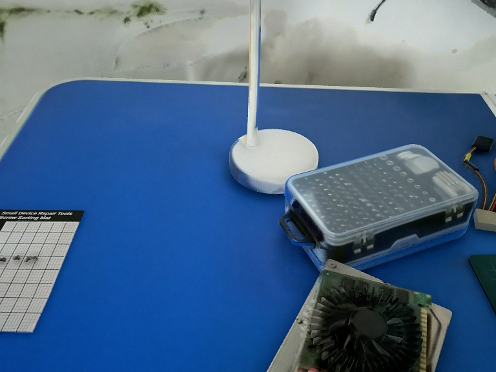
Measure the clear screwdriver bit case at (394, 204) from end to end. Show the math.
True size ≈ 17.6 cm
Opposite edges: (286, 233), (470, 184)
Apparent size = √((470 − 286)² + (233 − 184)²) = 190 px
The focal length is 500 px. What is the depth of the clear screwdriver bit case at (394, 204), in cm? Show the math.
Depth = focal length × true size ÷ apparent size = 500 × 17.6 ÷ 190 = 46.3 cm
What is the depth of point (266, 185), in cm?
51.0
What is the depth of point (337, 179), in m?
0.46
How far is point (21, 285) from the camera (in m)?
0.42
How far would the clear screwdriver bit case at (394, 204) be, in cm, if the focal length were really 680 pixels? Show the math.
Depth = focal length × true size ÷ apparent size = 680 × 17.6 ÷ 190 = 63.0 cm
